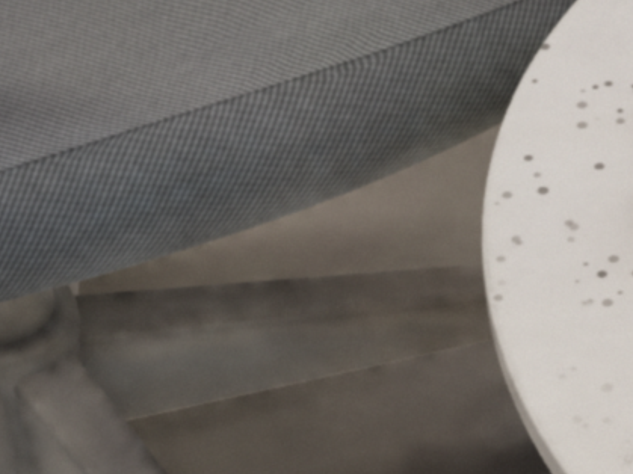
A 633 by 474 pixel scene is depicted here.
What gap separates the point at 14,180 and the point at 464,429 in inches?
22.38

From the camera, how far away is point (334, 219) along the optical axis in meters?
1.722

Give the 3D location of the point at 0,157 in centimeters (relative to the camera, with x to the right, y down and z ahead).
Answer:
(-11.3, -2.8, 106.7)

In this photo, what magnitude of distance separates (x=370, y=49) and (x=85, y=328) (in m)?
0.355

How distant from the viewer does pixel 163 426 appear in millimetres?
1612

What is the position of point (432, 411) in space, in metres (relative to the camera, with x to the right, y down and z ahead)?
(0.063, 0.094, 1.598)

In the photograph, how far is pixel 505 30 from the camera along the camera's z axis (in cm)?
110.2

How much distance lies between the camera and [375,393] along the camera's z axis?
5.292 ft

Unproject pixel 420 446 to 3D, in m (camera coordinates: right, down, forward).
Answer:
(0.055, 0.111, 1.580)

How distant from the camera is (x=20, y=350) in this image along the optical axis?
1.369 m

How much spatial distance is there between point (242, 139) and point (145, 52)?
0.055 metres

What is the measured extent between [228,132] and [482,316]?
42.5 cm

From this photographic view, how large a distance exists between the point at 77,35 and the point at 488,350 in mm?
564

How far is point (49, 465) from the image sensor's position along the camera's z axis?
54.85 inches

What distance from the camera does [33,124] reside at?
1.076m

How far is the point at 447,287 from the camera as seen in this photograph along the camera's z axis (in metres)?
1.463

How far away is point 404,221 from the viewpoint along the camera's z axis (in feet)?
5.626
